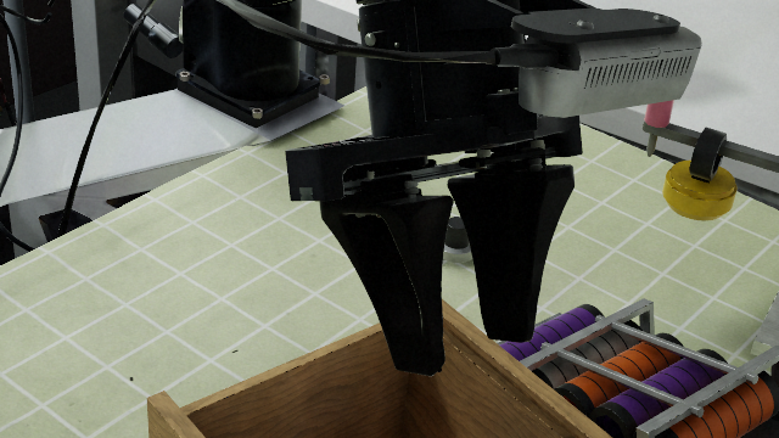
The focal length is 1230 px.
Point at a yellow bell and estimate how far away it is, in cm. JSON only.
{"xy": [705, 196], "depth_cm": 78.6}
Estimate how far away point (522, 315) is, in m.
0.501
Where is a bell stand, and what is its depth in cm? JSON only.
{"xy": [745, 157], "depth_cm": 77.6}
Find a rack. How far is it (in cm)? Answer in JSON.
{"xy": [650, 428], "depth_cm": 59.7}
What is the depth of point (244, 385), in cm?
57.9
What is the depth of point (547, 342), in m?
0.715
